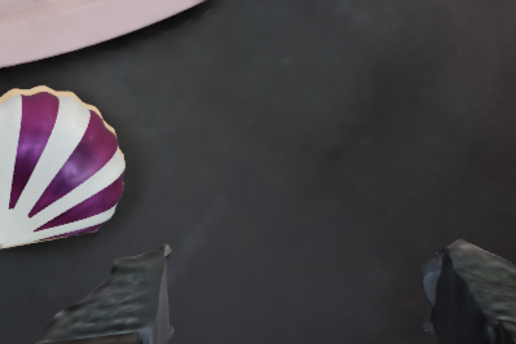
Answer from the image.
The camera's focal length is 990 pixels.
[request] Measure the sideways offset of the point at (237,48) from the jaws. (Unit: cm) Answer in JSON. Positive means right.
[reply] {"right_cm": -1.2}
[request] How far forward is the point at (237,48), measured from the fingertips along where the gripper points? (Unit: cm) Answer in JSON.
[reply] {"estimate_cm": 21.8}
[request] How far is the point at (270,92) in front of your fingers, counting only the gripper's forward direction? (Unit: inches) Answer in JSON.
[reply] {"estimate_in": 8.4}
